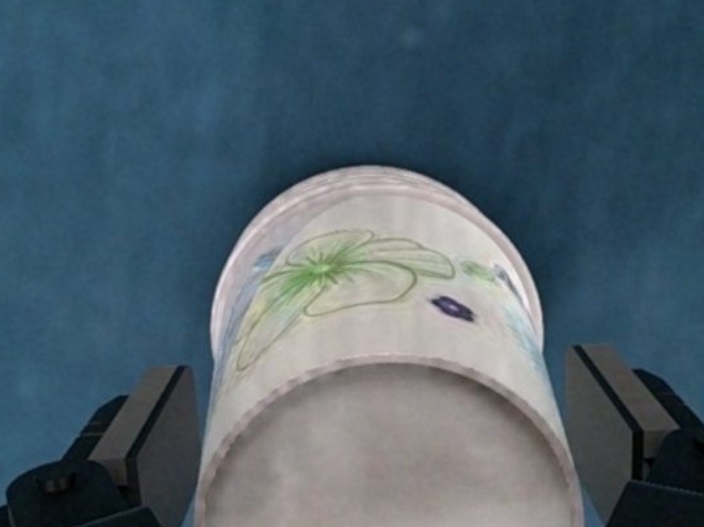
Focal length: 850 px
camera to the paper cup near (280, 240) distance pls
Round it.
approximately 17 centimeters

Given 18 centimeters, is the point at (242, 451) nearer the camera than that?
yes

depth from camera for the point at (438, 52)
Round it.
approximately 20 centimeters

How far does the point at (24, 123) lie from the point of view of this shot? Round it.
approximately 20 centimeters

